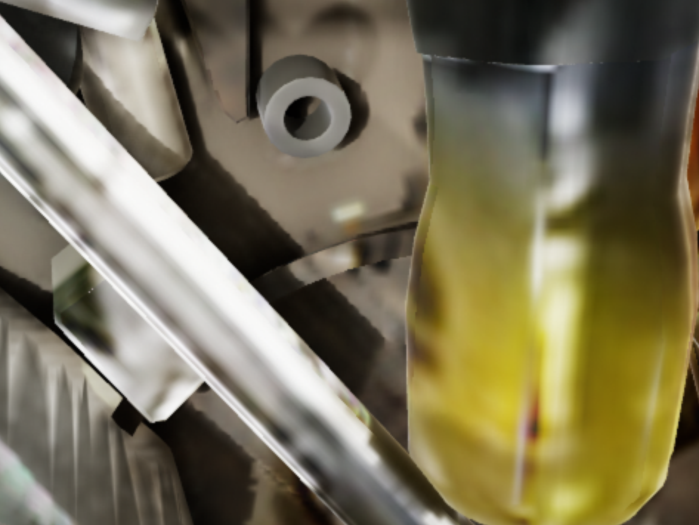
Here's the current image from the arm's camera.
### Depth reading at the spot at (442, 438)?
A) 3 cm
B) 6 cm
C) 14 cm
C

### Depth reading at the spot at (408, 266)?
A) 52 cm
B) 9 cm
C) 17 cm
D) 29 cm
C

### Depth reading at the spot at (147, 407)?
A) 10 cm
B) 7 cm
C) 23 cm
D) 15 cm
D

